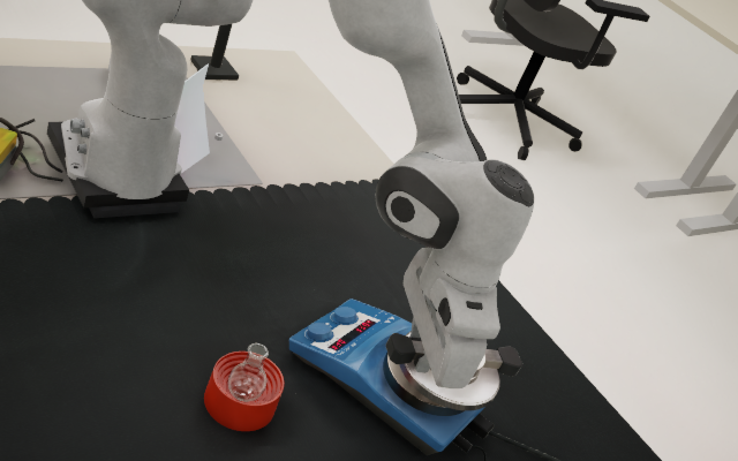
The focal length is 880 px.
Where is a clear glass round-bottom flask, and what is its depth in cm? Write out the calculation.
Position in the image: (247, 388)
Edges: (230, 371), (265, 373)
Size in pixels = √((265 - 230)² + (373 - 371)²) = 35 px
Physical size ≈ 4.4 cm
Depth = focal length × physical size / size in pixels = 880 × 4.4 / 35 = 110.6 cm
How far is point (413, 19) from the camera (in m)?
0.960
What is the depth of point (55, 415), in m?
1.060
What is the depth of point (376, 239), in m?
1.582
